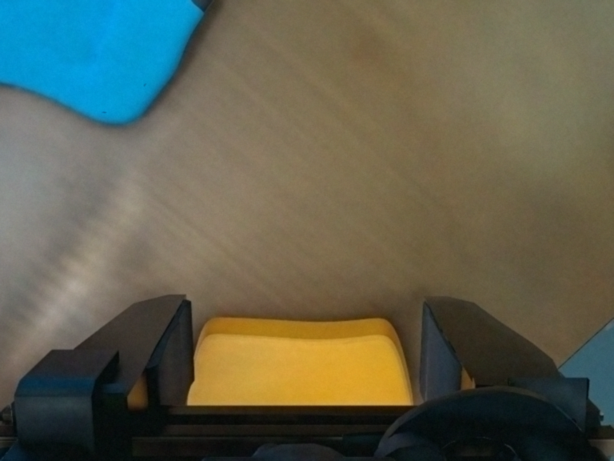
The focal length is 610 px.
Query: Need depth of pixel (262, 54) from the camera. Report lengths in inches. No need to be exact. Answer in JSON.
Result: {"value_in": 5}
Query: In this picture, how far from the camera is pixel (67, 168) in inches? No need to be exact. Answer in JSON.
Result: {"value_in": 6}
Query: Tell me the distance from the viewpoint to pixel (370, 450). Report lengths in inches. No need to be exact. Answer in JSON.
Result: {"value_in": 4}
